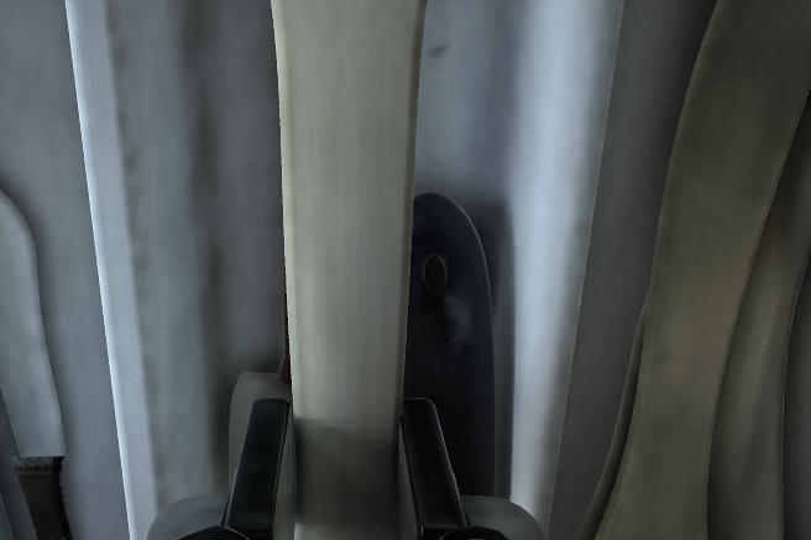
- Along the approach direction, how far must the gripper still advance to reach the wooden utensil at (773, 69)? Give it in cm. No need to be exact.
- 3cm
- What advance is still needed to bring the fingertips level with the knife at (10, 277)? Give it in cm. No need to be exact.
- 5cm
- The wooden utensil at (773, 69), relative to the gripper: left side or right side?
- right
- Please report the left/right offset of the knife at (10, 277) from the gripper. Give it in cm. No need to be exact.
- left by 9cm
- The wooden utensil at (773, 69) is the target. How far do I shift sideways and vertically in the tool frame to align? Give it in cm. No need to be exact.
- right by 9cm and up by 7cm
